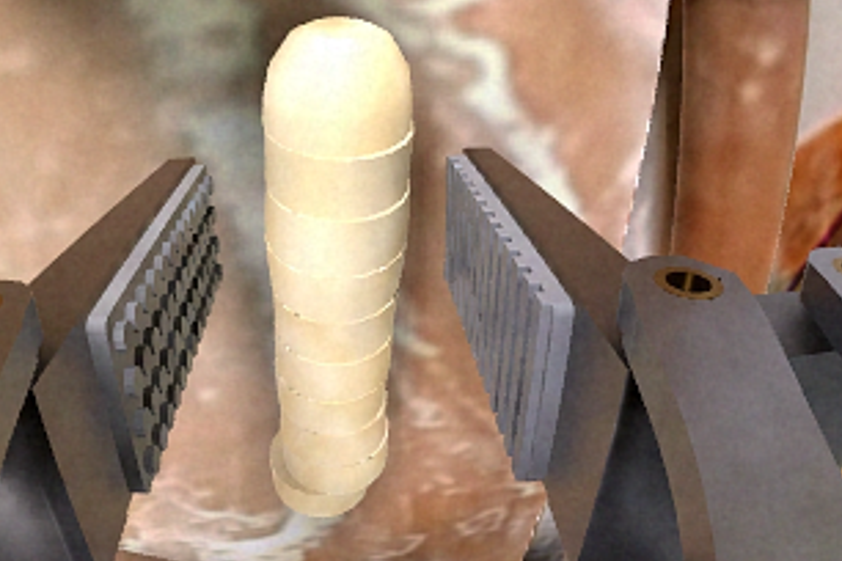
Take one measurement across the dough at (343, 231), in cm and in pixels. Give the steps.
True span ≈ 2.4 cm
Opposite edges: (267, 235), (406, 229)
Span in pixels = √((406 - 267)² + (235 - 229)²) = 139 px
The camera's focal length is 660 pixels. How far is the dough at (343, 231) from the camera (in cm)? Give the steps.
Distance from the camera = focal length × true span / span in pixels = 660 × 2.4 / 139 = 11.4 cm
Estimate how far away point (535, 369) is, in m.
0.060
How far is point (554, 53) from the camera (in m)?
0.114
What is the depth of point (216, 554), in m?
0.207
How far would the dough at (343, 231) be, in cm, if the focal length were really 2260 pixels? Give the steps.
Distance from the camera = focal length × true span / span in pixels = 2260 × 2.4 / 139 = 39.0 cm
